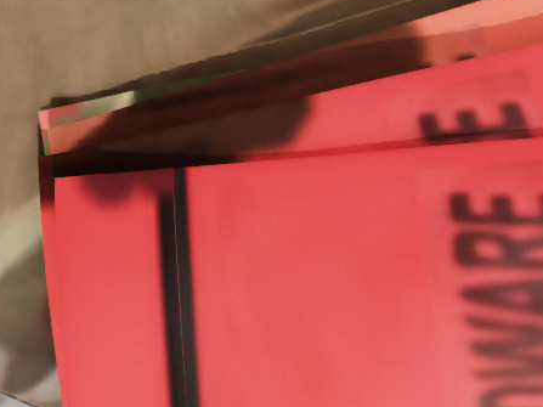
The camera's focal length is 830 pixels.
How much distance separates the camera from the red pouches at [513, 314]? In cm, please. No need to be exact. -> Roughly 24 cm.
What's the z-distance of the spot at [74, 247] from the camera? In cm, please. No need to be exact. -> About 25 cm.
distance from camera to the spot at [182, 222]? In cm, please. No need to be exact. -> It's 25 cm away.
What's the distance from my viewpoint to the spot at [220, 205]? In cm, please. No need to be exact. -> Roughly 25 cm.
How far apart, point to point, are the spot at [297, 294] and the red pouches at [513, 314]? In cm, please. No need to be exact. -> Roughly 6 cm.
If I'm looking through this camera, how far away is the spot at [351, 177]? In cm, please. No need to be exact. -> It's 25 cm away.
